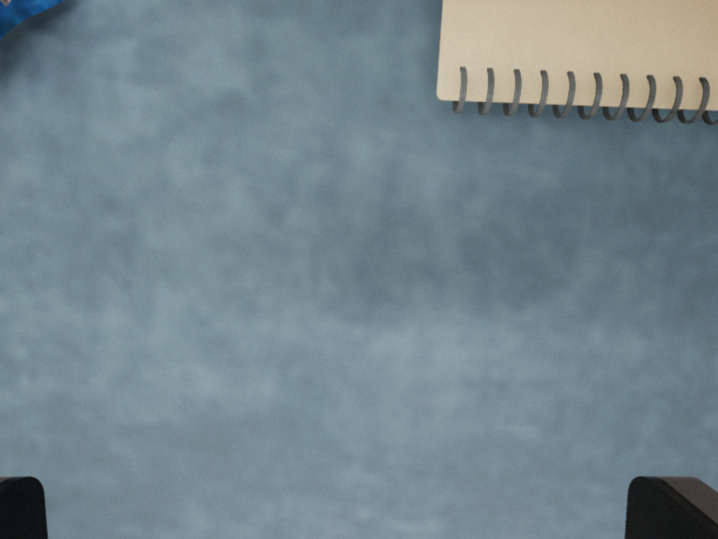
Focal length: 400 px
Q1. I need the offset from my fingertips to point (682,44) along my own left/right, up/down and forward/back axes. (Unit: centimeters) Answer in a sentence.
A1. You'd move 10.4 centimeters right, 10.2 centimeters up and 7.1 centimeters forward.

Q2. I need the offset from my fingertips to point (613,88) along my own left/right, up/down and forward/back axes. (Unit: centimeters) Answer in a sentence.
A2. You'd move 8.4 centimeters right, 8.9 centimeters up and 7.1 centimeters forward.

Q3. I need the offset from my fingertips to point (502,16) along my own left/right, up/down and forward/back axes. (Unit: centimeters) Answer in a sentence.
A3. You'd move 4.8 centimeters right, 11.0 centimeters up and 7.0 centimeters forward.

